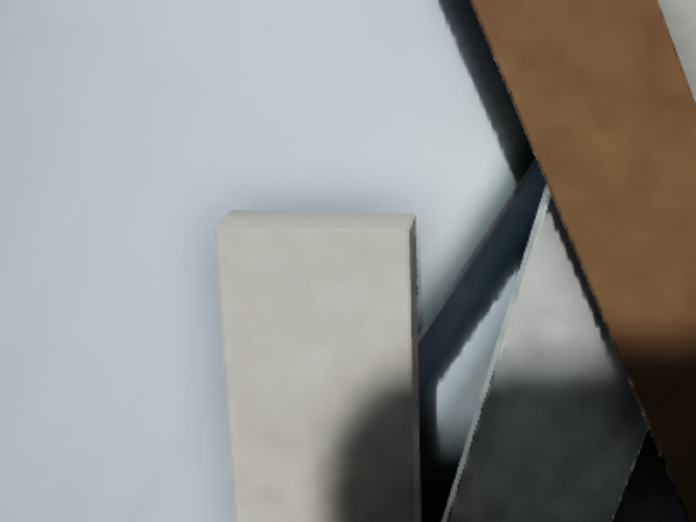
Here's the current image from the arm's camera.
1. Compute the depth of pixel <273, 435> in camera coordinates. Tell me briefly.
I'd estimate 87 mm.
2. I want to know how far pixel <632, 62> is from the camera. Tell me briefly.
Maybe 72 mm.
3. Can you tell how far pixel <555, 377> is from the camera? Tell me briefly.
85 mm, roughly.
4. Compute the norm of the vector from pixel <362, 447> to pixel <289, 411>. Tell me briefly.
The distance is about 5 mm.
